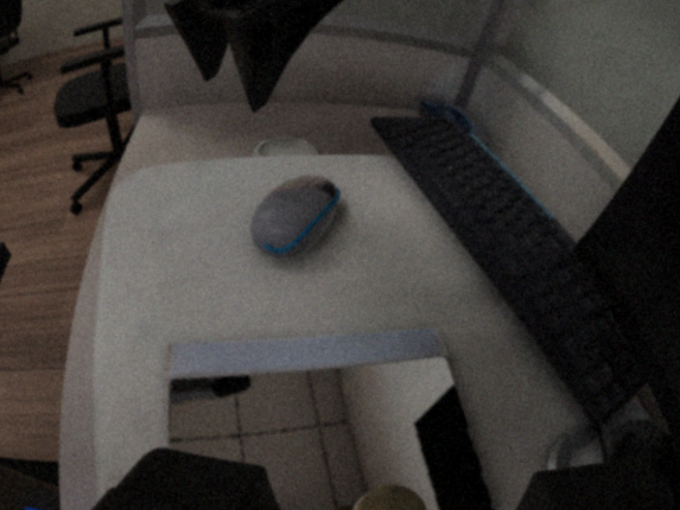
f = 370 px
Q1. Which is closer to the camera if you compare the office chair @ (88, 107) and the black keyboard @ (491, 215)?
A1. Going with the black keyboard.

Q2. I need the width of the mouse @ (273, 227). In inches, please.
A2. Roughly 2.3in.

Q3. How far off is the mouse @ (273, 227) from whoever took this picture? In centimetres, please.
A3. About 28.2cm.

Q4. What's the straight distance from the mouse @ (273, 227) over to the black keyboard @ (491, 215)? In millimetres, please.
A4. It comes to 218mm.

